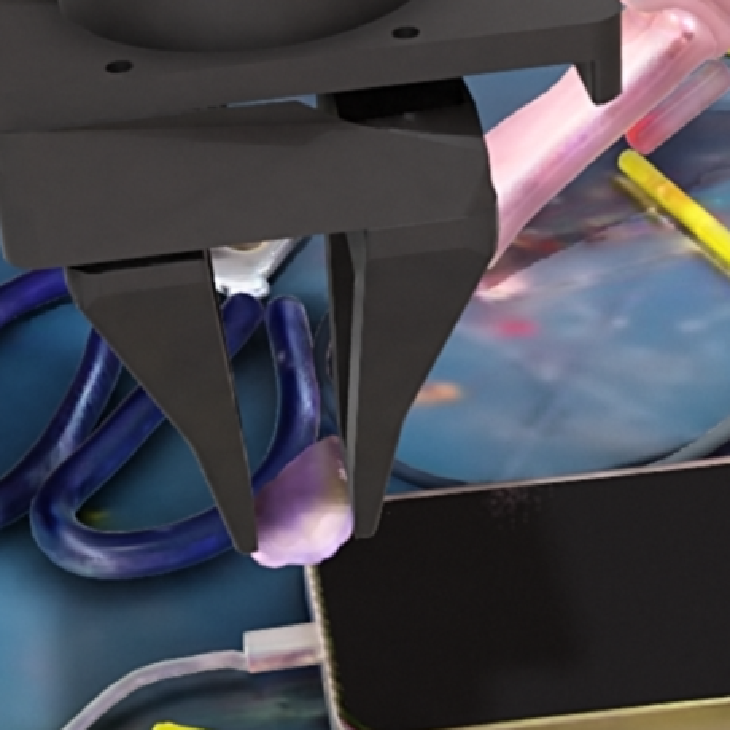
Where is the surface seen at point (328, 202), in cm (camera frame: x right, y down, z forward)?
(-0.5, -2.3, 34.4)

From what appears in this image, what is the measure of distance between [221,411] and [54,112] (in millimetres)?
62

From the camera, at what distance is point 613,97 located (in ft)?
1.12

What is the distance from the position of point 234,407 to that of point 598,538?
162 millimetres

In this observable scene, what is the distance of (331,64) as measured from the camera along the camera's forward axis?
0.33 metres

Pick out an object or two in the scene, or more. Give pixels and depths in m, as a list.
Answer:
- phone (710,578): 0.506 m
- blue handled scissors (59,484): 0.538 m

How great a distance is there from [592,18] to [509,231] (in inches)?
10.26

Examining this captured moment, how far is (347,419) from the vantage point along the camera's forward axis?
0.41 metres

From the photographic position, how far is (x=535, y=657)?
488mm

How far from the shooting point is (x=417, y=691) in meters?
0.48

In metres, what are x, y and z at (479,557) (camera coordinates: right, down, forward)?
(0.024, 0.041, 0.511)

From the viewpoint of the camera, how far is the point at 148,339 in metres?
0.35

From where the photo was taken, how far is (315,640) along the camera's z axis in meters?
0.50

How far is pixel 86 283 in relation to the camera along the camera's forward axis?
0.34 m
